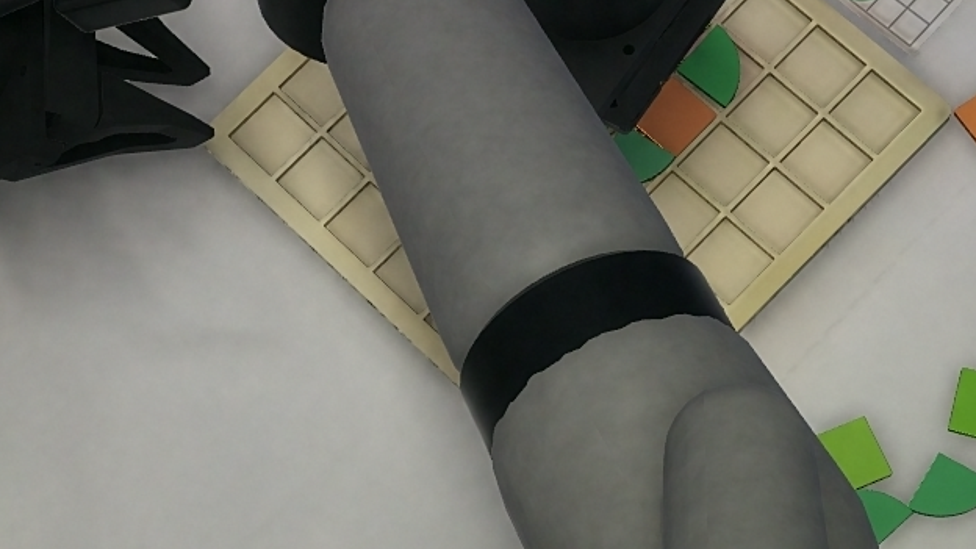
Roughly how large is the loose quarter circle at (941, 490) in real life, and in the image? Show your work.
True size ~ 2.2 cm
Edge pixels: (923, 480), (974, 508)
Size in pixels = sqrt((974 - 923)**2 + (508 - 480)**2) = 58 px
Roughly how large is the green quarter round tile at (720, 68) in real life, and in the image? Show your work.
True size ~ 2.4 cm
Edge pixels: (696, 47), (738, 84)
Size in pixels = sqrt((738 - 696)**2 + (84 - 47)**2) = 56 px
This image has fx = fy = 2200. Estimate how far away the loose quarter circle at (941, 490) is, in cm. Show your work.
Depth = focal length * true size / size in pixels = 2200 * 2.2 / 58 = 83.4 cm
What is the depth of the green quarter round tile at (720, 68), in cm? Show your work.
Depth = focal length * true size / size in pixels = 2200 * 2.4 / 56 = 94.3 cm
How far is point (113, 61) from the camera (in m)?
0.845
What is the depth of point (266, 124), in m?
0.916
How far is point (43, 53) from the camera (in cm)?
76.7
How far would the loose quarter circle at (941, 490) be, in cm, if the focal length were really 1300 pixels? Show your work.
Depth = focal length * true size / size in pixels = 1300 * 2.2 / 58 = 49.3 cm
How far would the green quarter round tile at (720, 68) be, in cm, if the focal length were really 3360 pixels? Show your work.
Depth = focal length * true size / size in pixels = 3360 * 2.4 / 56 = 144.0 cm
